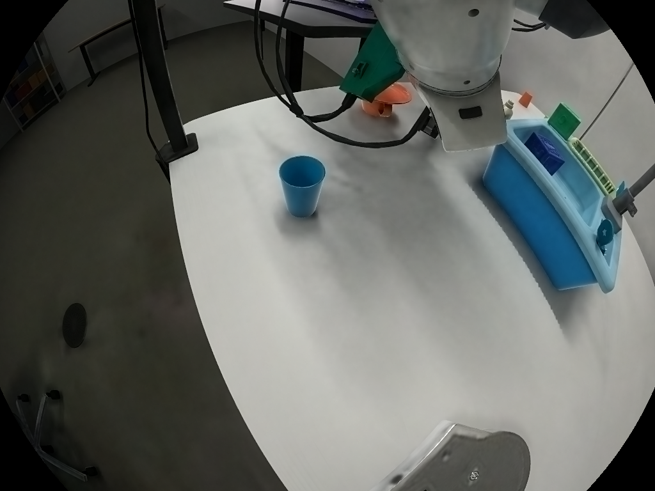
Prompt: From the small teal utensil at x=602, y=238, how far is the green block at x=563, y=117?
Response: Around 28.4 cm

Prompt: Could you check if the green block at x=563, y=117 is closer to the camera than 60 cm?
Response: Yes

Prompt: How far does the camera sit from the small teal utensil at x=602, y=238?
Response: Around 15.5 cm

